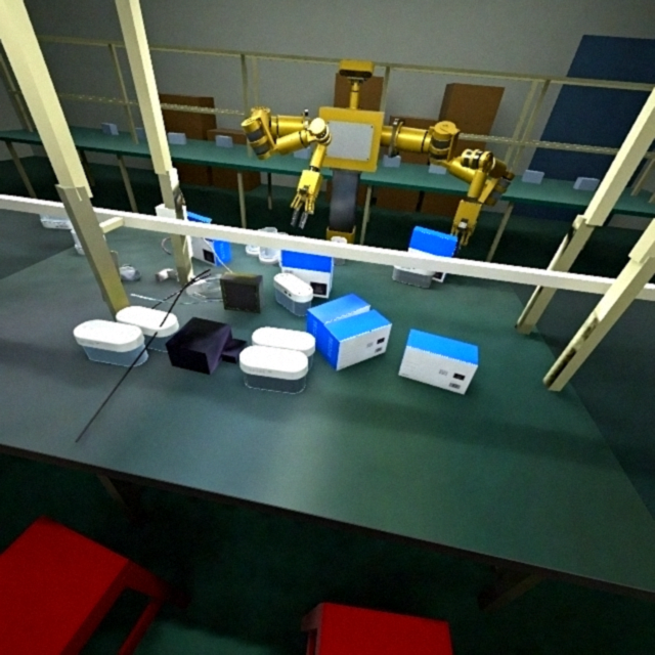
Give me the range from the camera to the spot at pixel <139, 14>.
0.789 m
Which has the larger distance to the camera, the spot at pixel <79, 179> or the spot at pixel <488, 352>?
the spot at pixel <488, 352>
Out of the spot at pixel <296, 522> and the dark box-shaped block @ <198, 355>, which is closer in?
the dark box-shaped block @ <198, 355>
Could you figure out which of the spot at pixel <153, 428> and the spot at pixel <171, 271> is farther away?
the spot at pixel <171, 271>
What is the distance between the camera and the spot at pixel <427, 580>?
1.148 m
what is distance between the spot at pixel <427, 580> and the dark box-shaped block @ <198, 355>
1.151 m
